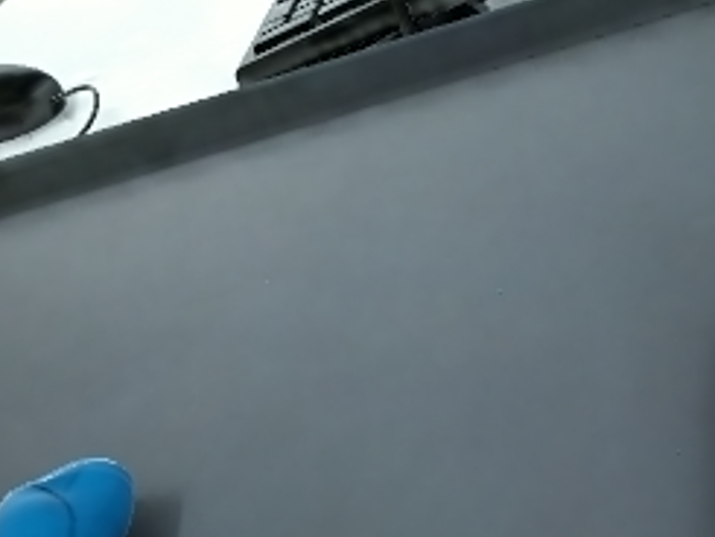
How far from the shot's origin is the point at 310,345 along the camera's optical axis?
0.45 metres

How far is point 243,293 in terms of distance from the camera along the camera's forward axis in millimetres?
499

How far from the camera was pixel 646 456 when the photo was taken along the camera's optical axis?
337 millimetres

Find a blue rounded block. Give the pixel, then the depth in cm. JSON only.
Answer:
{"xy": [68, 509], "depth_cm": 36.0}

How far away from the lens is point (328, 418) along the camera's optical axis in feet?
1.32

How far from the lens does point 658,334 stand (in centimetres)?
38.4

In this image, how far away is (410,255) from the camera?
0.48m

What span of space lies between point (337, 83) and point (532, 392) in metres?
0.28

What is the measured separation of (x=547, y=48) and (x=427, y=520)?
32.5cm

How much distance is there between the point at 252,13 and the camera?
36.20 inches

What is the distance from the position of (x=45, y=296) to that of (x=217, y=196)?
7.9 centimetres

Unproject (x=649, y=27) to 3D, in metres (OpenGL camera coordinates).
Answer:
(0.123, 0.102, -0.612)

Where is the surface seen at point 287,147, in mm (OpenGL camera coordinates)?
(-29, 51, -623)

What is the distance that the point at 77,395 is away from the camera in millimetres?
471
